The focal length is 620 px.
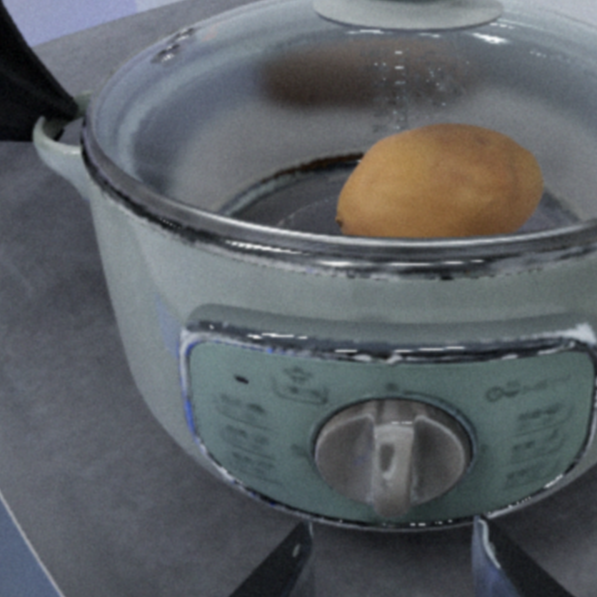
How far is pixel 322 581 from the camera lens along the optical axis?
0.702 ft

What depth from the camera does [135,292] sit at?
0.182 metres

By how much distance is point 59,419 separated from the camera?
0.925 feet

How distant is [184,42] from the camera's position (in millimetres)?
215

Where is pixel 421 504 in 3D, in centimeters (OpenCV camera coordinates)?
(3.2, 5.6, 16.1)

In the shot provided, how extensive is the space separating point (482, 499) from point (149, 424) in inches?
6.43

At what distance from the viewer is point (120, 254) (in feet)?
0.589

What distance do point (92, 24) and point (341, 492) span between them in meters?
1.608

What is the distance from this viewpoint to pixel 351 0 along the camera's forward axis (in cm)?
19.9

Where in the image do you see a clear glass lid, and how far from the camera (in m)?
(534, 115), 0.150 m

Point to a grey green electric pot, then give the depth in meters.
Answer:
(462, 389), 0.142 meters

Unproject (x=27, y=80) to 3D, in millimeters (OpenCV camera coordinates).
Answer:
(-119, -89, 240)

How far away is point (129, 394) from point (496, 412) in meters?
0.196

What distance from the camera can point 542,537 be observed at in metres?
0.215

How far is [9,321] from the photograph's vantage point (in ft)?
1.112

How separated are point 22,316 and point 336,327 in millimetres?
262
